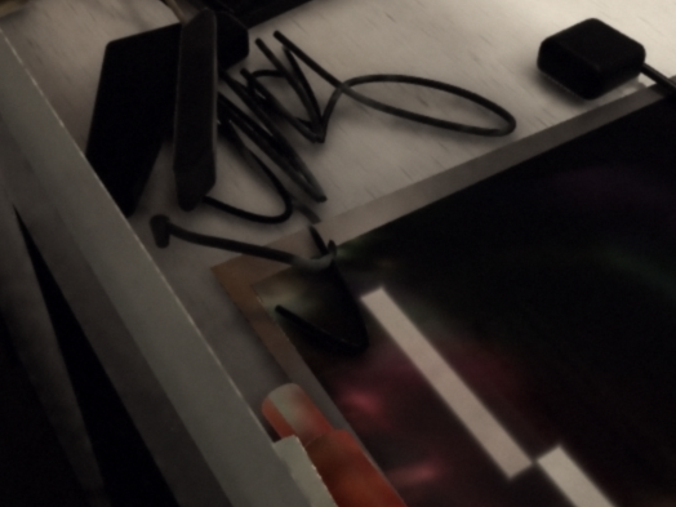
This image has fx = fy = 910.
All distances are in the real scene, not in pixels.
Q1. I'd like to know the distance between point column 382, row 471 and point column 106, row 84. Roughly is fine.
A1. ~12 inches

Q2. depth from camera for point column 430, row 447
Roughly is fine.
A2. ~16 inches

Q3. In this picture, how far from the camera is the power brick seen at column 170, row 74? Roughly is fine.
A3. ~23 inches

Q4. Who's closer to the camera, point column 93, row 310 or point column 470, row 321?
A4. point column 93, row 310

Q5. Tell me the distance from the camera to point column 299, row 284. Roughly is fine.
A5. ~19 inches

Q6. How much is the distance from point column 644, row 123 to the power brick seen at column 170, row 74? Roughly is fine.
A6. ~12 inches

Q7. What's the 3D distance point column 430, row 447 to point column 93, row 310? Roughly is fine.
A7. ~6 inches

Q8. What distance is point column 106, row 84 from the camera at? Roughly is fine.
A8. ~22 inches

